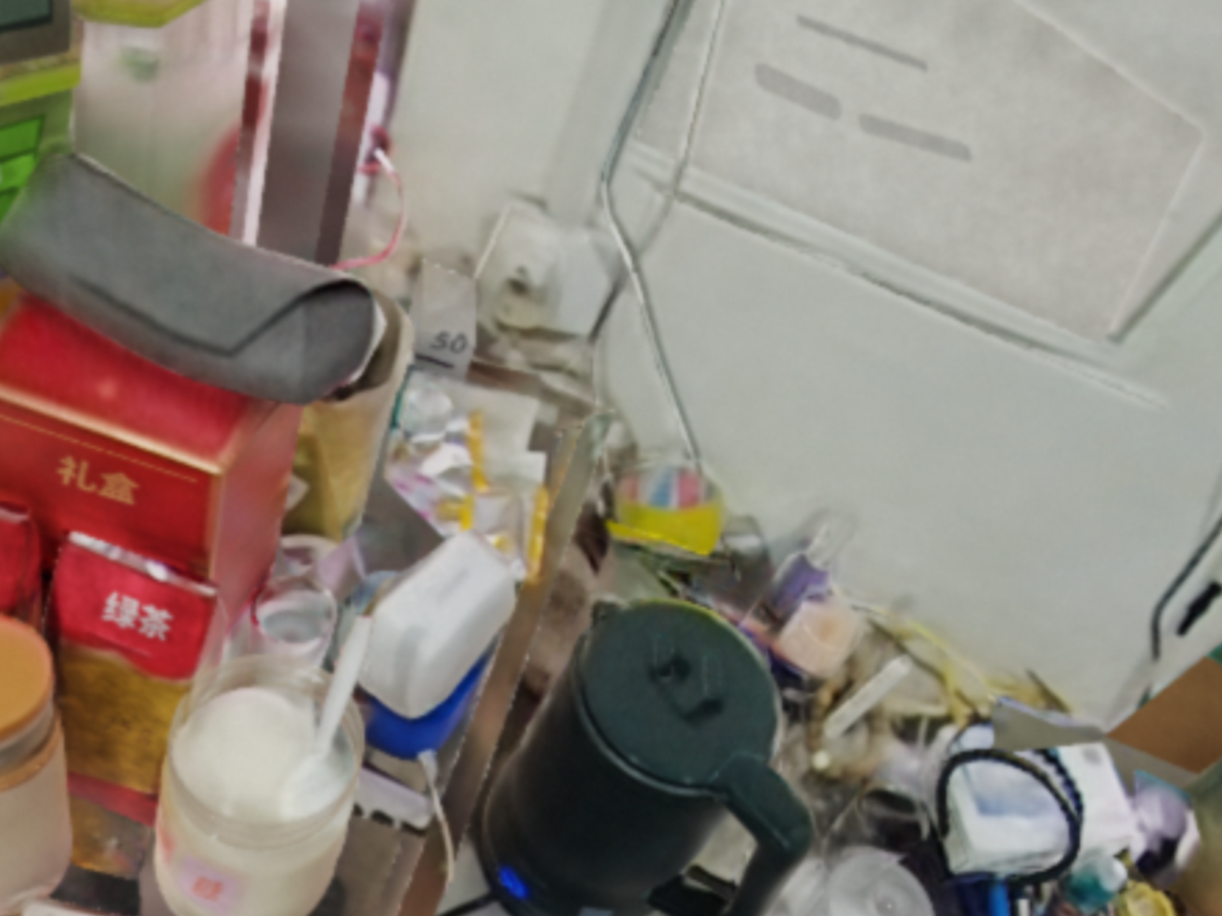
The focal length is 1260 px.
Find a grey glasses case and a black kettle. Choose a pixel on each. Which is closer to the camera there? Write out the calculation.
Grey glasses case: at (260, 313), depth ~ 57.7 cm
Black kettle: at (560, 842), depth ~ 84.3 cm
Comparison: 57.7 < 84.3
Closer to the camera: grey glasses case
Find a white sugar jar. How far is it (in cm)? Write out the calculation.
Pixel: (249, 850)
Opposite edges: (164, 758), (358, 783)
Apparent size = sqrt((358 - 164)**2 + (783 - 758)**2) = 196 px
Physical size ~ 9.2 cm
Distance from the camera = focal length * physical size / apparent size = 1260 * 9.2 / 196 = 59.1 cm
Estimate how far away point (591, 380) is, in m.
1.041
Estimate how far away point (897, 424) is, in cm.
99.5
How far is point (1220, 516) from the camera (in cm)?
98.1
